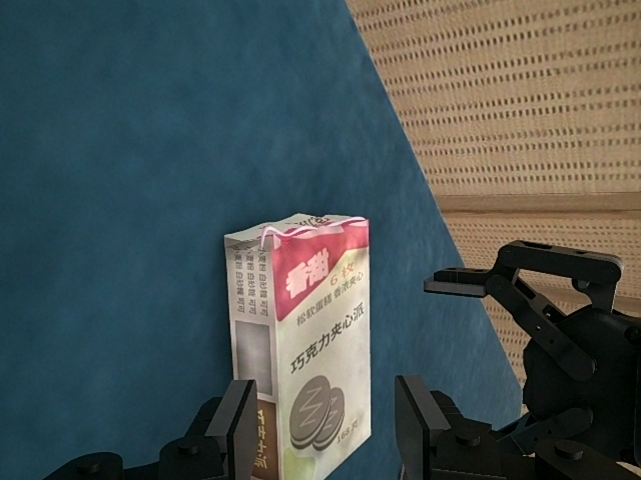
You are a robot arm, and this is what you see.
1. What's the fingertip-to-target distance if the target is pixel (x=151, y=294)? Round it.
13 centimeters
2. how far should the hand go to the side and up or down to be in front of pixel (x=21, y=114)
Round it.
Left: 11 centimeters; up: 9 centimeters
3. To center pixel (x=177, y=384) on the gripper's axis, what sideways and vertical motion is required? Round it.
Left: 7 centimeters; down: 3 centimeters
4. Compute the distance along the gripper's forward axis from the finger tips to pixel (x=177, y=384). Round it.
11 centimeters
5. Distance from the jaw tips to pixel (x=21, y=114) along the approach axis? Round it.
5 centimeters
